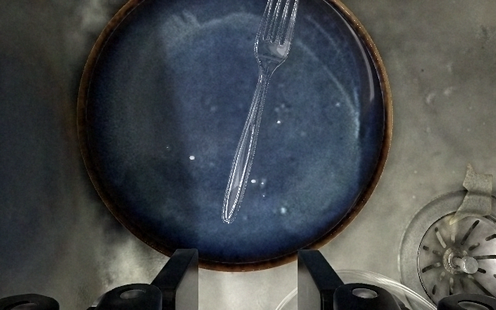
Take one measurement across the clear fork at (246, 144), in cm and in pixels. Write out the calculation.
Actual size ≈ 13.8 cm
Opposite edges: (227, 223), (273, 41)
Size in pixels = √((273 - 227)² + (223 - 41)²) = 188 px
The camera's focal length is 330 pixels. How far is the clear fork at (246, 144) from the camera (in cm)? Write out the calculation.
Depth = focal length · actual size / size in pixels = 330 · 13.8 / 188 = 24.2 cm
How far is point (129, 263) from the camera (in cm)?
23.0
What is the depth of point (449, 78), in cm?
26.9
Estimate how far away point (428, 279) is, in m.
0.262
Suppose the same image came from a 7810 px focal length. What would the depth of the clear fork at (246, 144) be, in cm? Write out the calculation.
Depth = focal length · actual size / size in pixels = 7810 · 13.8 / 188 = 573.3 cm
